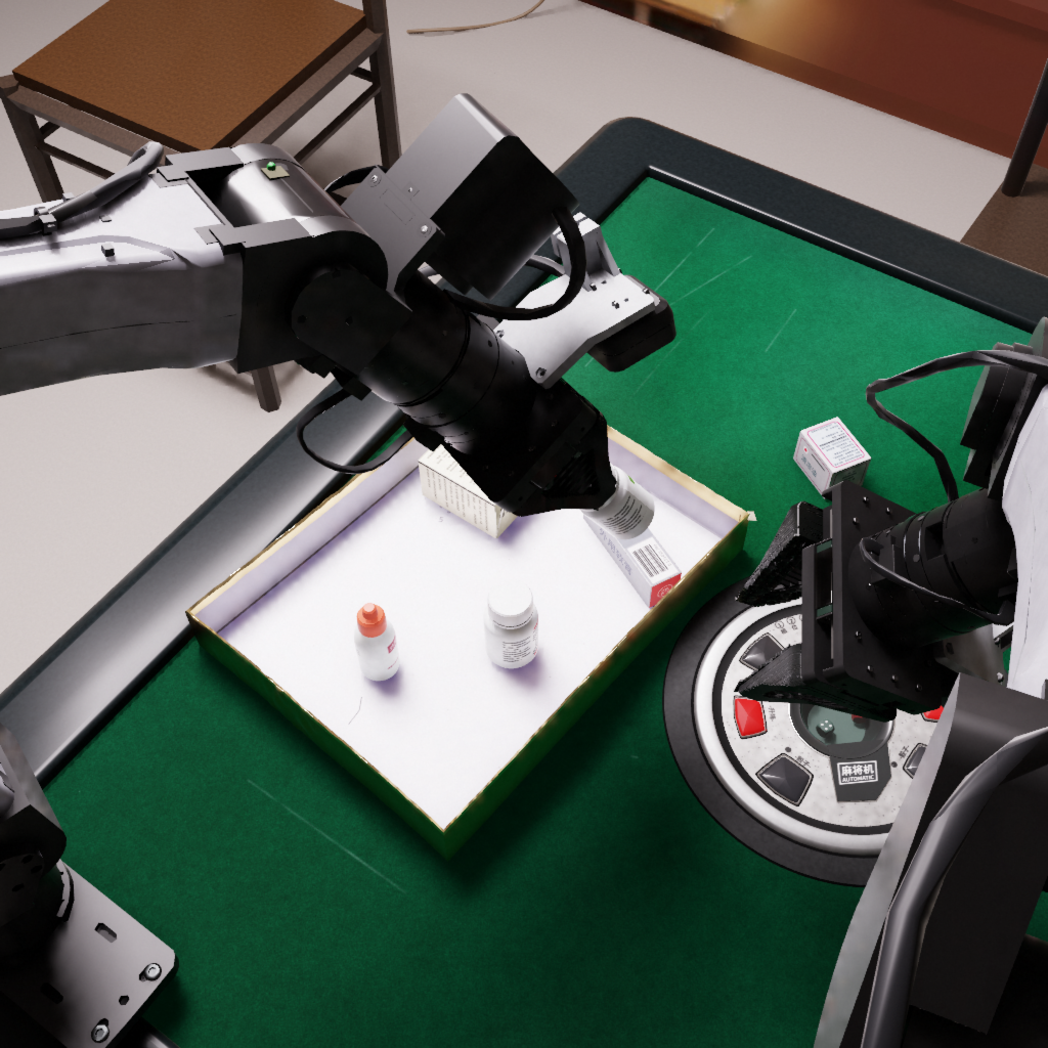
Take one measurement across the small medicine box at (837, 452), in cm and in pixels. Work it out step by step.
Actual size ≈ 4.5 cm
Edge pixels: (807, 476), (855, 439)
Size in the image = √((855 − 807)² + (476 − 439)²) = 61 px
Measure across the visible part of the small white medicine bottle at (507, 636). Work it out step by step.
Actual size ≈ 3.6 cm
Edge pixels: (484, 638), (538, 634)
Size in the image = √((538 − 484)² + (638 − 634)²) = 54 px
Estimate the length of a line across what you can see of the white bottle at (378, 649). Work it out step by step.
Actual size ≈ 2.7 cm
Edge pixels: (357, 654), (398, 646)
Size in the image = √((398 − 357)² + (654 − 646)²) = 42 px
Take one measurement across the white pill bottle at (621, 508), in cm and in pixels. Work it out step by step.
Actual size ≈ 3.3 cm
Edge pixels: (605, 530), (640, 485)
Size in the image = √((640 − 605)² + (530 − 485)²) = 57 px
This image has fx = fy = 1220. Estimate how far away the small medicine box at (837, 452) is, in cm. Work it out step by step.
Distance = focal length × actual size ÷ size in the image = 1220 × 4.5 ÷ 61 = 90.0 cm
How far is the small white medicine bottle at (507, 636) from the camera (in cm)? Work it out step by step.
Distance = focal length × actual size ÷ size in the image = 1220 × 3.6 ÷ 54 = 81.3 cm
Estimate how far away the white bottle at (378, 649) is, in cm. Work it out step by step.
Distance = focal length × actual size ÷ size in the image = 1220 × 2.7 ÷ 42 = 78.4 cm
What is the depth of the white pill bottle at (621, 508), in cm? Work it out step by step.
Distance = focal length × actual size ÷ size in the image = 1220 × 3.3 ÷ 57 = 70.6 cm
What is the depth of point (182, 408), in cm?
195.4
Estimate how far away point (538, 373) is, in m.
0.59
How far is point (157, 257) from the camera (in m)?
0.42
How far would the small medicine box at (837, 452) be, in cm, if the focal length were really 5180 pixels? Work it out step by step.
Distance = focal length × actual size ÷ size in the image = 5180 × 4.5 ÷ 61 = 382.1 cm
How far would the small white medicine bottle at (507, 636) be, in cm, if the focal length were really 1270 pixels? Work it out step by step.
Distance = focal length × actual size ÷ size in the image = 1270 × 3.6 ÷ 54 = 84.7 cm
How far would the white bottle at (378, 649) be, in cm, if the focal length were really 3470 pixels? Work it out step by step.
Distance = focal length × actual size ÷ size in the image = 3470 × 2.7 ÷ 42 = 223.1 cm
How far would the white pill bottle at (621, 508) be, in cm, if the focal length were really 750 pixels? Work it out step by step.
Distance = focal length × actual size ÷ size in the image = 750 × 3.3 ÷ 57 = 43.4 cm
